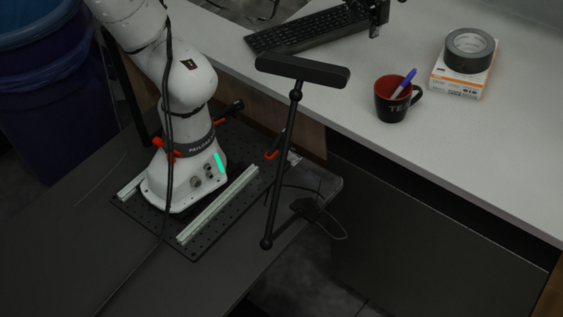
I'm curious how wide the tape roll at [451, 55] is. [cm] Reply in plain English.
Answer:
The breadth of the tape roll at [451, 55] is about 11 cm.
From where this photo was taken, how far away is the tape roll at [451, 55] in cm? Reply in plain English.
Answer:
The z-distance from the camera to the tape roll at [451, 55] is 145 cm.
